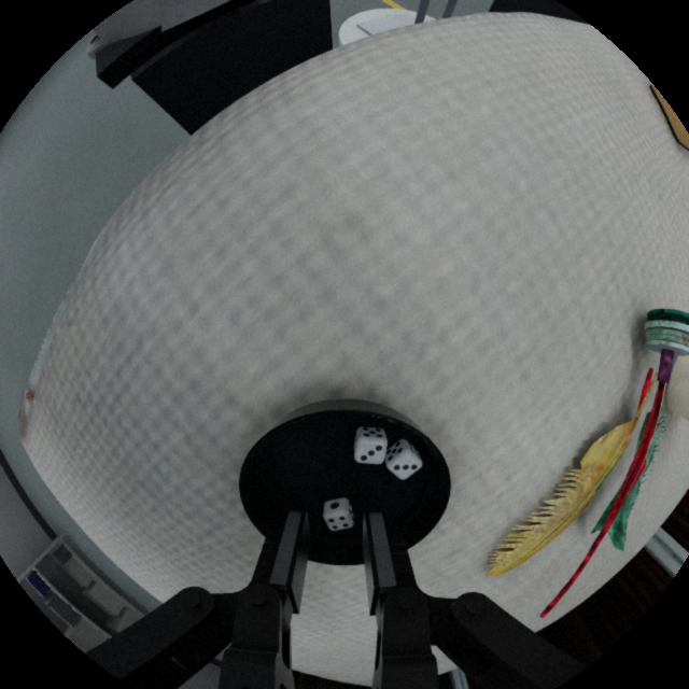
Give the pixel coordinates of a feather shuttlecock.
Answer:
(599, 454)

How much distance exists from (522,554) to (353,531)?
0.117 metres

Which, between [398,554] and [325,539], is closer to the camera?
[398,554]

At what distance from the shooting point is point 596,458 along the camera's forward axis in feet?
0.343

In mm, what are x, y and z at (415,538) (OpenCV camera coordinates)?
(31, 85, 99)

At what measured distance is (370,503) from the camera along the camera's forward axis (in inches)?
4.35

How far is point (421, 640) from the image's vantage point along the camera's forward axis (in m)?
0.038

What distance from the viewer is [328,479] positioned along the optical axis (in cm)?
10.8

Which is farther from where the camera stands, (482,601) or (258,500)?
(258,500)

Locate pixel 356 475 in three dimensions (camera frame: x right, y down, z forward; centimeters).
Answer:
(0.5, 5.5, 10.8)

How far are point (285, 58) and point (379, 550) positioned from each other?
0.986ft

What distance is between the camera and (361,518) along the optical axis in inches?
4.42

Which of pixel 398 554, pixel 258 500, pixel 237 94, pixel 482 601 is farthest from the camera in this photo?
pixel 237 94

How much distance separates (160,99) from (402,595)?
28.6cm

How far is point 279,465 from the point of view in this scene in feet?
0.352

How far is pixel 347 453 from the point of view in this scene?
0.348ft

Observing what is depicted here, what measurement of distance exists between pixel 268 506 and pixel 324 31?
0.310 meters

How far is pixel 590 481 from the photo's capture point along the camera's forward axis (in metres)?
0.106

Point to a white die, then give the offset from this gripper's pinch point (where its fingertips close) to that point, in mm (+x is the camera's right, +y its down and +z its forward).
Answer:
[402,459], offset (24, -34, 5)
